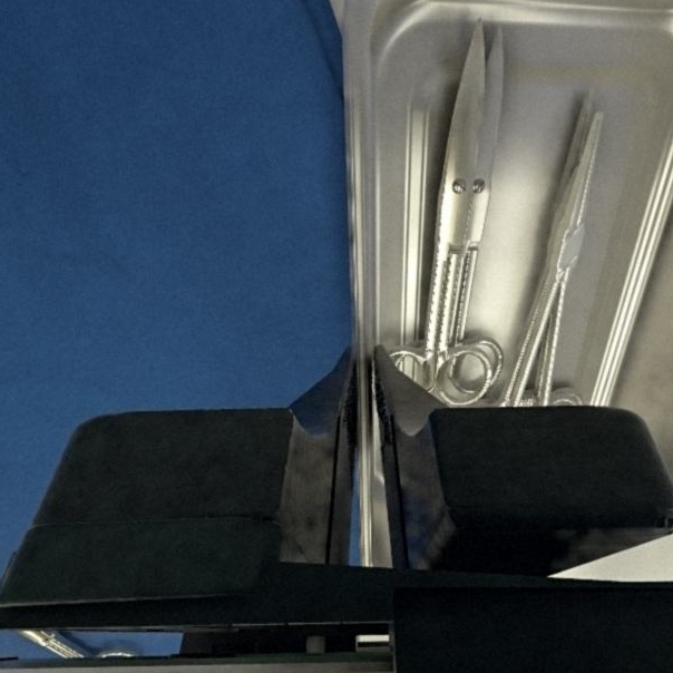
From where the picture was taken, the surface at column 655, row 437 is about 18.5 centimetres away.
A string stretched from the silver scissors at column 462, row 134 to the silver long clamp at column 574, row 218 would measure 5.4 centimetres.
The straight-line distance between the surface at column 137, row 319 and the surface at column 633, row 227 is 22.2 centimetres.
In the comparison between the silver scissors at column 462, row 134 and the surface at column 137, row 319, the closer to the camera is the silver scissors at column 462, row 134.
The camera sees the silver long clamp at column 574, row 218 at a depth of 14.0 centimetres.
